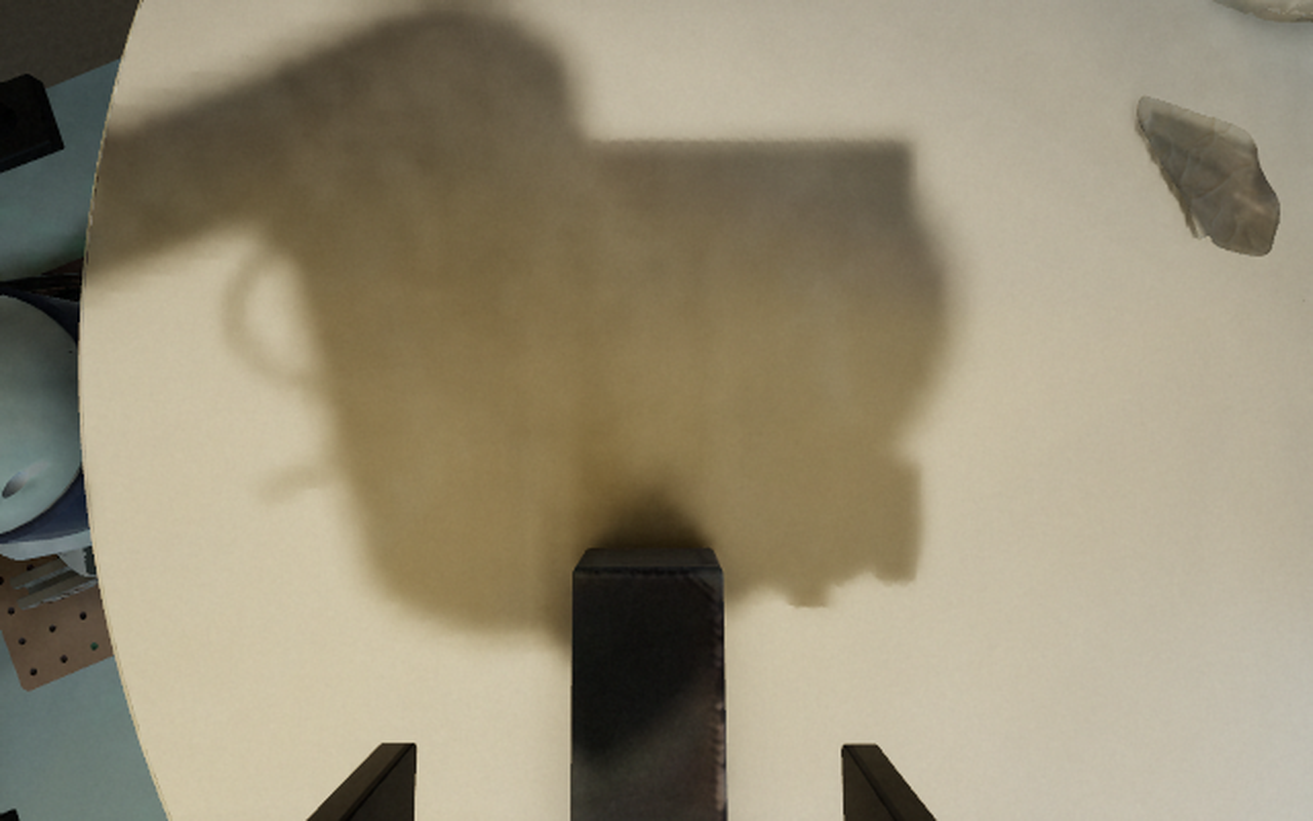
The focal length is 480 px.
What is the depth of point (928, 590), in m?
0.179
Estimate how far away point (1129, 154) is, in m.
0.186
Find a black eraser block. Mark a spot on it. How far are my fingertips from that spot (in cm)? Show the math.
Where the fingertips would meet: at (634, 754), depth ≈ 10.7 cm
Black eraser block: at (669, 627), depth ≈ 15.1 cm
Ahead = object depth - fingertip depth = 15.1 - 10.7 = 4.4 cm
Right of the fingertips ≈ 0.9 cm
Down from the fingertips ≈ -0.9 cm
Distance = √(ahead² + right² + down²) = √(4.4² + 0.9² + (-0.9)²) = 4.6 cm
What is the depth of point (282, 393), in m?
0.185
